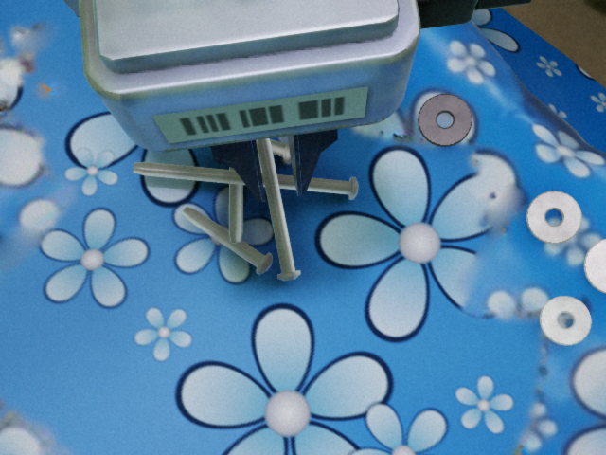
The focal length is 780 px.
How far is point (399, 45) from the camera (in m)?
0.094
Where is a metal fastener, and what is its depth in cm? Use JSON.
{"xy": [270, 171], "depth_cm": 25.8}
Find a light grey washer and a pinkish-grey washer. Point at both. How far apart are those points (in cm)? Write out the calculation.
Light grey washer: pixel (569, 204), depth ~ 26.1 cm
Pinkish-grey washer: pixel (432, 136), depth ~ 27.2 cm
Gap across the image ~ 5.1 cm
Depth gap = 27.2 - 26.1 = 1.1 cm
Total distance = sqrt(gap across the image**2 + depth gap**2) = sqrt(5.1**2 + 1.1**2) = 5.2 cm
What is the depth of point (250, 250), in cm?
26.0
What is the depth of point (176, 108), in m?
0.099
